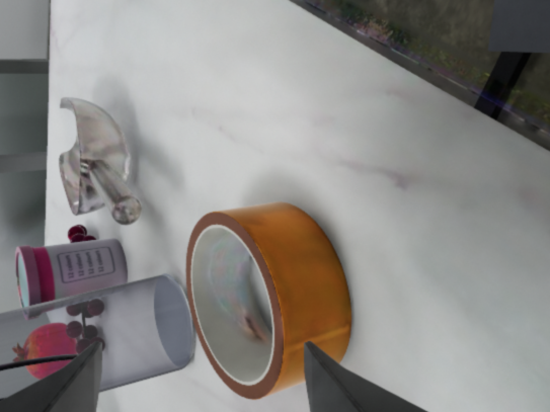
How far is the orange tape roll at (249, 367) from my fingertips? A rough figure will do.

Roughly 10 cm.

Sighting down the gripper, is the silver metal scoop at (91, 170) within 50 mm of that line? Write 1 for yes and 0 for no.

0

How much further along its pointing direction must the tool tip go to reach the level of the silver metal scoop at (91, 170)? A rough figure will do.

It's 24 cm.

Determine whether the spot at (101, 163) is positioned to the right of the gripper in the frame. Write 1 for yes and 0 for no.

0

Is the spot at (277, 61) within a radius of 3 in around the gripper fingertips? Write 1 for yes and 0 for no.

0

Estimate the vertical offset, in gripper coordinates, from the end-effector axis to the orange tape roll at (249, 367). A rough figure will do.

Shift 4 cm down.

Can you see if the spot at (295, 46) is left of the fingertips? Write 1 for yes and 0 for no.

0

